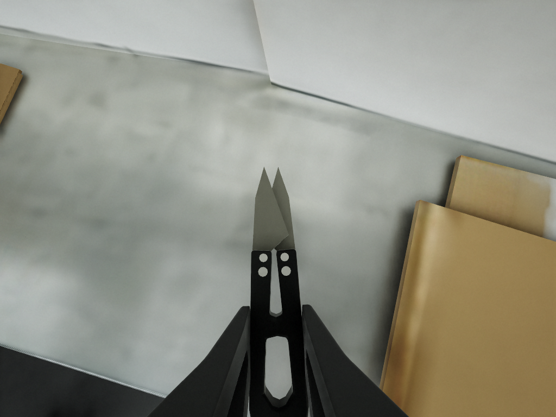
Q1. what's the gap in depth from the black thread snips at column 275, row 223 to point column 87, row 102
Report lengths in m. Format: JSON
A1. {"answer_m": 0.087}

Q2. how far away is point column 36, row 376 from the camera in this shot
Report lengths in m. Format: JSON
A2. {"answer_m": 0.719}

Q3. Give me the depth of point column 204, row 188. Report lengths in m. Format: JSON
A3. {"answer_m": 0.185}

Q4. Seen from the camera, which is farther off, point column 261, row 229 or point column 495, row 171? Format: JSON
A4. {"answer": "point column 495, row 171"}

